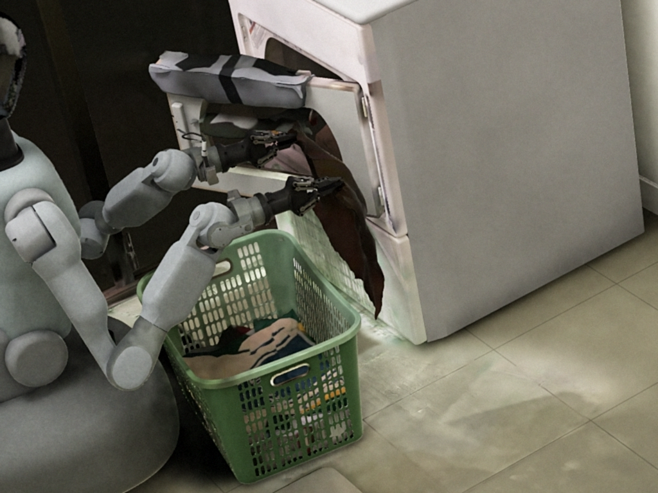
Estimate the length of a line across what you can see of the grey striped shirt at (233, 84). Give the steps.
Physical size ≈ 20.6 cm
Edge pixels: (231, 138), (235, 54)
Apparent size = sqrt((235 - 231)^2 + (138 - 54)^2) = 84 px
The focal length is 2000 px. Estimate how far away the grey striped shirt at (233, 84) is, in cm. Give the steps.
Distance from the camera = focal length * physical size / apparent size = 2000 * 20.6 / 84 = 490.5 cm
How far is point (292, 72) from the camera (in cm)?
467.1
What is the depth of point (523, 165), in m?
4.850
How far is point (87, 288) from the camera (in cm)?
423.1
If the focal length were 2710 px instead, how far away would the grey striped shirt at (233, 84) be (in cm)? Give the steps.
Distance from the camera = focal length * physical size / apparent size = 2710 * 20.6 / 84 = 664.6 cm
